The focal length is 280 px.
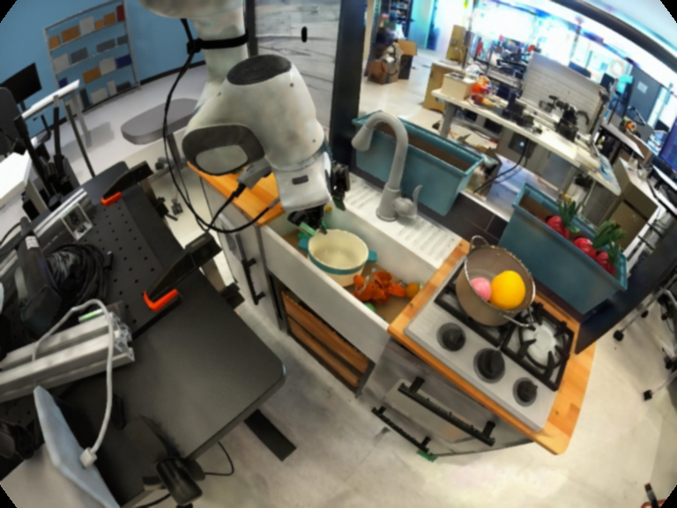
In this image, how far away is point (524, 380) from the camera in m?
0.35

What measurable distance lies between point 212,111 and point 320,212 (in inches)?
9.90

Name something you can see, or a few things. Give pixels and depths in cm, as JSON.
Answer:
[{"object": "oven door", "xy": [422, 400], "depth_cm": 40.0}, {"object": "metal cooking pot", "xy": [496, 257], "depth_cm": 43.1}, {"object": "black cable coil", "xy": [58, 267], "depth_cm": 23.4}, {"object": "red radish", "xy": [608, 265], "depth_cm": 32.5}, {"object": "stove knob", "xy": [494, 369], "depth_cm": 34.3}, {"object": "grey cabinet door", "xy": [248, 257], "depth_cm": 75.1}]

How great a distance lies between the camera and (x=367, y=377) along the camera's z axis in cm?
65.5

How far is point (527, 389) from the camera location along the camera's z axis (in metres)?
0.32

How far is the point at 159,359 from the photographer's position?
9.23 inches

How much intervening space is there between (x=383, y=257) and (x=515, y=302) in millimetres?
303

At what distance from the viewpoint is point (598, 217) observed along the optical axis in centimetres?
111.6

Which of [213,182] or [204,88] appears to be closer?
[204,88]

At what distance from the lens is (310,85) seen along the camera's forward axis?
0.58m

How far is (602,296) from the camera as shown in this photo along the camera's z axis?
1.101 ft

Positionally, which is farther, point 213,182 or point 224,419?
point 213,182

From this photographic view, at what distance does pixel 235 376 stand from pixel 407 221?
464 millimetres

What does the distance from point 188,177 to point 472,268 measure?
1779mm

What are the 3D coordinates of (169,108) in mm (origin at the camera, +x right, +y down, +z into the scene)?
(-989, -850, 1298)

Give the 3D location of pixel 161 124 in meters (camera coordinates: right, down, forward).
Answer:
(-0.901, -0.658, 1.139)

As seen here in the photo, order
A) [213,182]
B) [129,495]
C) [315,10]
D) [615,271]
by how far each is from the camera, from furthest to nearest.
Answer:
[213,182] → [315,10] → [615,271] → [129,495]

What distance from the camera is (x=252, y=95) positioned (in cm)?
24.5
